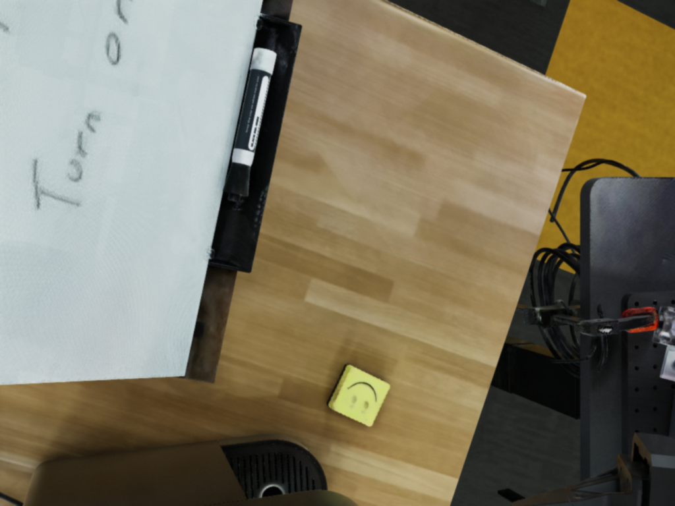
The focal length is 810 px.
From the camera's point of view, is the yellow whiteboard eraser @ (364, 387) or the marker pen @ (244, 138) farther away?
the yellow whiteboard eraser
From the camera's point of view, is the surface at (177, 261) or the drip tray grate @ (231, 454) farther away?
the drip tray grate @ (231, 454)
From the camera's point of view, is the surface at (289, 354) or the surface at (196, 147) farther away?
the surface at (289, 354)
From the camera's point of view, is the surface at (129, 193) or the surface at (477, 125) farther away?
the surface at (477, 125)
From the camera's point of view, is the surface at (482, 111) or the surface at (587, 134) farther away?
the surface at (587, 134)
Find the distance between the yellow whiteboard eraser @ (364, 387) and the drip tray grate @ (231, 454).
roughly 6.2 in
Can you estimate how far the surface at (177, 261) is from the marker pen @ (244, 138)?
roughly 4.4 in
